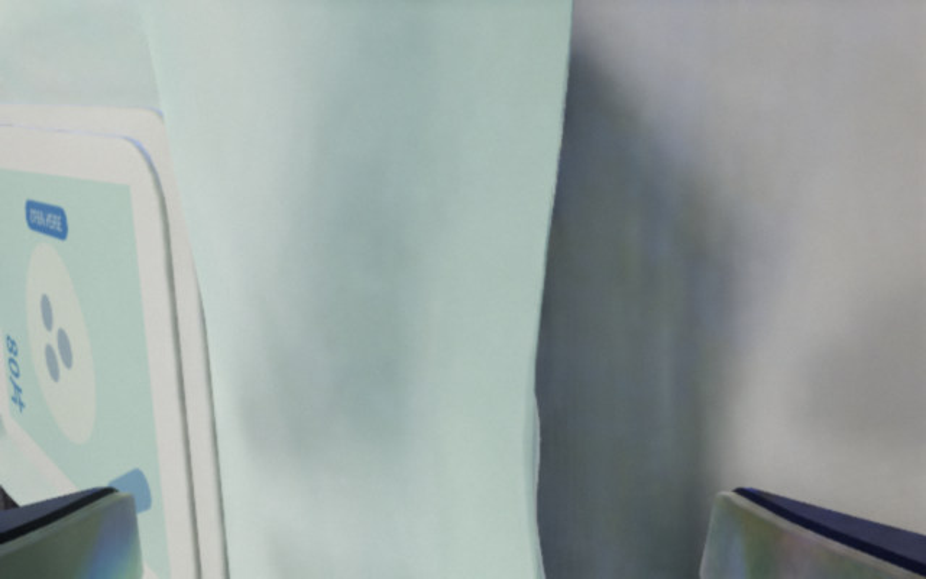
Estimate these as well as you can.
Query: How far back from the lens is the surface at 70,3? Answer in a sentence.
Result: From the lens, the surface at 70,3 is about 76 millimeters away.
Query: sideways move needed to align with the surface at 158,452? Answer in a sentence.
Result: For the fingers to line up with the surface at 158,452, the hand should shift 39 millimeters to the left.
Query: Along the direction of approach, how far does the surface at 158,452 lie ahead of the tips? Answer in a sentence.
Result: To be level with the surface at 158,452, the gripper must still advance 28 millimeters.
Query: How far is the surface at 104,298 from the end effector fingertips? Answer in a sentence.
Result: The gap between the jaw tips and the surface at 104,298 is about 65 millimeters.
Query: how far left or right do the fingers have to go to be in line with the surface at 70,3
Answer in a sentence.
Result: To line the gripper up with the surface at 70,3, it needs to move 40 millimeters to the left.
